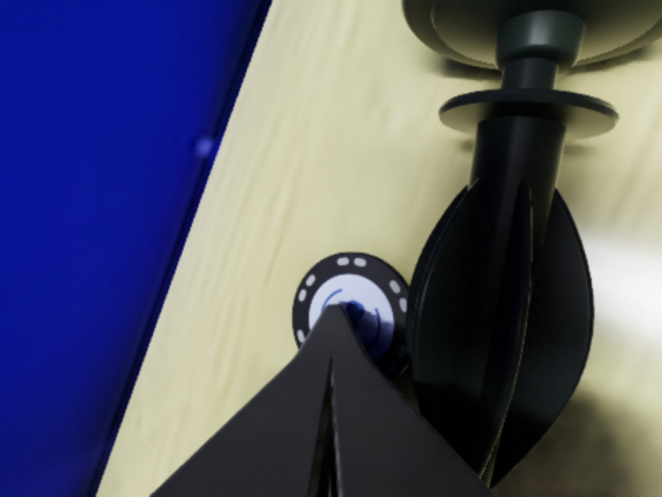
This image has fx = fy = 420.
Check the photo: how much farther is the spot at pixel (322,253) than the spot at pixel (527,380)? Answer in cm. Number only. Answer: 5.2
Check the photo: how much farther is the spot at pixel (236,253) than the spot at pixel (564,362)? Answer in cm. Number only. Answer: 7.2
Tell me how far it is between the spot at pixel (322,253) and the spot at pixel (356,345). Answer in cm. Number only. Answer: 4.6
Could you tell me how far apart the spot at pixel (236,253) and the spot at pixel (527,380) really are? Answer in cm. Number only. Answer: 10.0
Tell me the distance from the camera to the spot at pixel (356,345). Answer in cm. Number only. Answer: 8.8
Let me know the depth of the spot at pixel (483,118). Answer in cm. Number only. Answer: 7.7
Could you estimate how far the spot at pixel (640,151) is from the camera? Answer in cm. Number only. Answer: 9.1
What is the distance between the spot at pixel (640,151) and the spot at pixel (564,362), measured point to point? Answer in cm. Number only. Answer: 5.2
